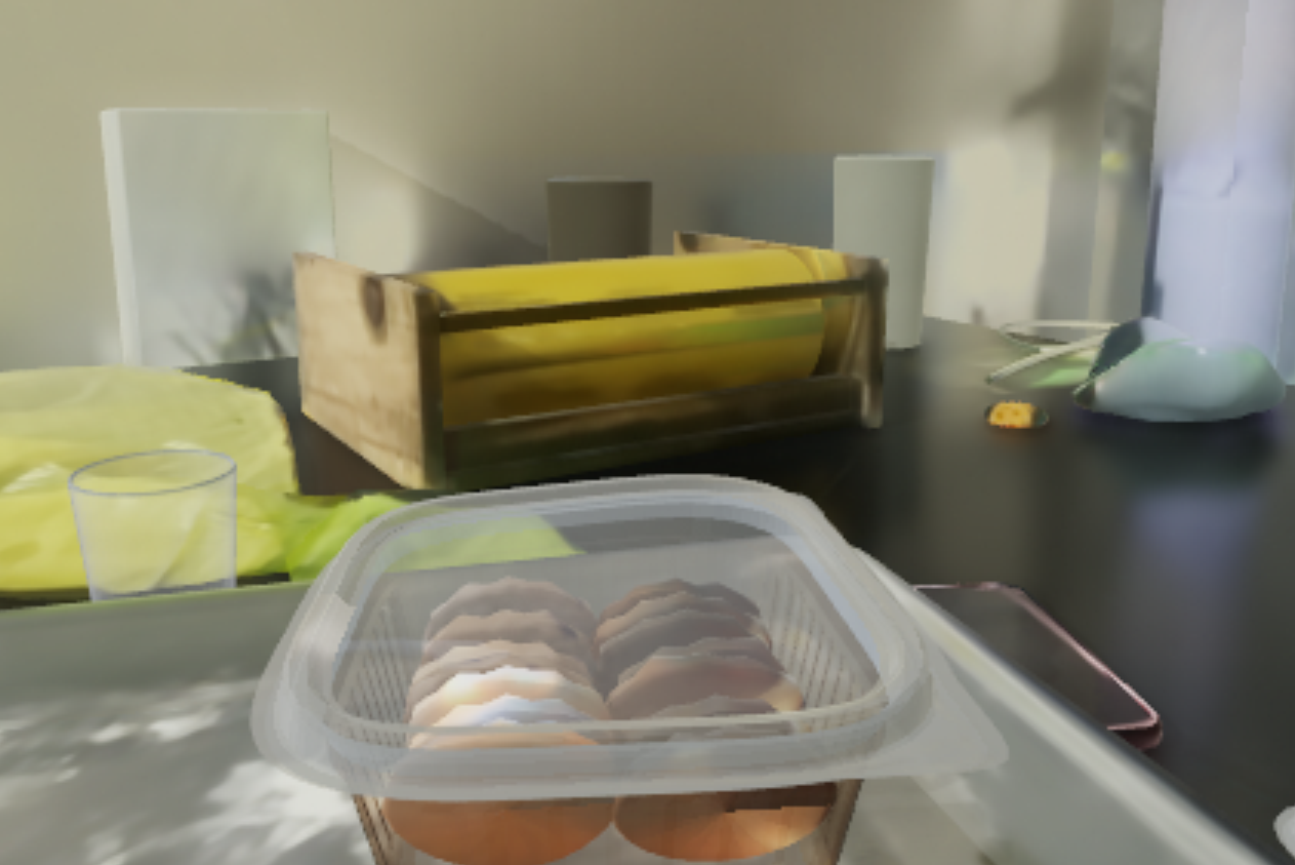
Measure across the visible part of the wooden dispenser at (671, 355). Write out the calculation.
True size ≈ 48.6 cm
Edge pixels: (298, 377), (885, 343)
Size in pixels = sqrt((885 - 298)^2 + (377 - 343)^2) = 588 px
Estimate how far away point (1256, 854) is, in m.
0.207
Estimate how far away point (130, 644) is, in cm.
31.4
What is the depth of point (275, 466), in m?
0.847
